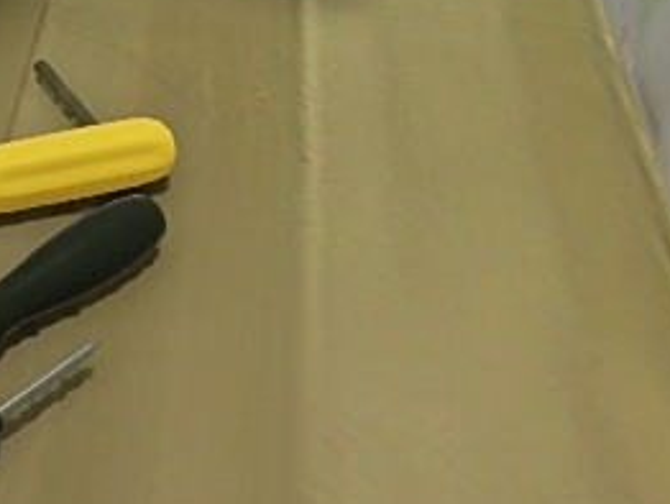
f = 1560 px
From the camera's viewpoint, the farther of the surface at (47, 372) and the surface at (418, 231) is the surface at (418, 231).
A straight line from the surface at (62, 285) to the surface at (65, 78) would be 4.3 in long.
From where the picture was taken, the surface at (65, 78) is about 18.6 in away.
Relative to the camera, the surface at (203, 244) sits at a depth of 16.6 in.
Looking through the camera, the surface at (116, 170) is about 16.6 in away.
